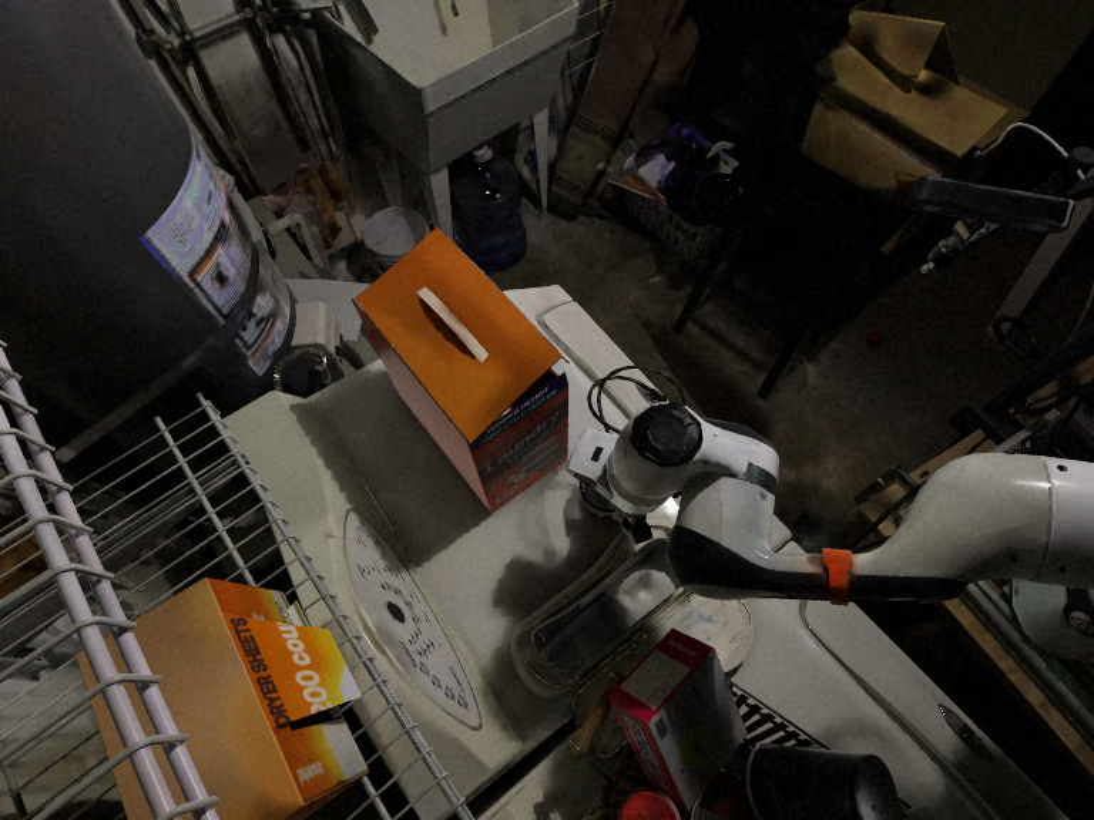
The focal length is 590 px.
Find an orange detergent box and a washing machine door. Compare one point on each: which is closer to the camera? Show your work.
Orange detergent box: at (517, 432), depth ~ 77.3 cm
Washing machine door: at (913, 694), depth ~ 85.5 cm
Compare the depths: 77.3 < 85.5
Answer: orange detergent box
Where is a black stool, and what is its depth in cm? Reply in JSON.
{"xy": [834, 224], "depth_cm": 156.4}
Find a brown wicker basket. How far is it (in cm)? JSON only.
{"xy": [597, 715], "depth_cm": 67.9}
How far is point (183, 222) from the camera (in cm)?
85.8
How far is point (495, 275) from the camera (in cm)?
236.3
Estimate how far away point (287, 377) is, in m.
1.20
